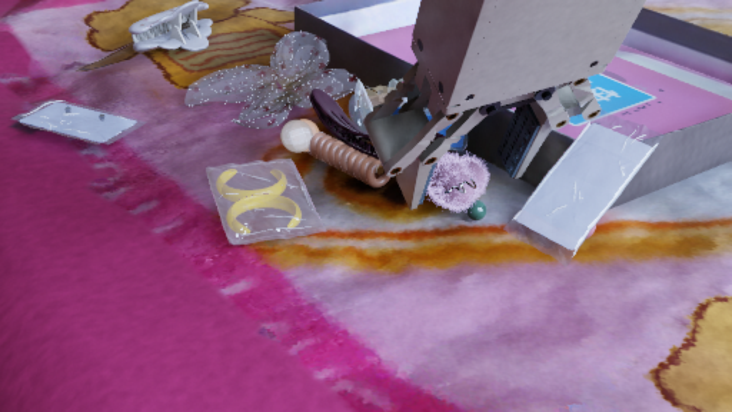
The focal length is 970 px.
Q1. From the camera, how far is the yellow hoop earrings at (242, 193) (cm)?
A1. 53.9 cm

Q2. What's the depth to the white card at (595, 176) (cm)?
A2. 51.1 cm

Q3. depth check: the pink pompom at (455, 180) beyond the sheer hair accessory at (300, 55)?
A3. no

Q4. Which one is more distant from the lens: the surface at (12, 351) or the stud earrings at (65, 113)?
A4. the stud earrings at (65, 113)

Q5. depth of the surface at (542, 165)
(in cm)
A5. 56.1 cm

Q6. I need to know which is nearer the camera, the dark purple hair clip at (342, 128) or the surface at (330, 15).
A6. the dark purple hair clip at (342, 128)

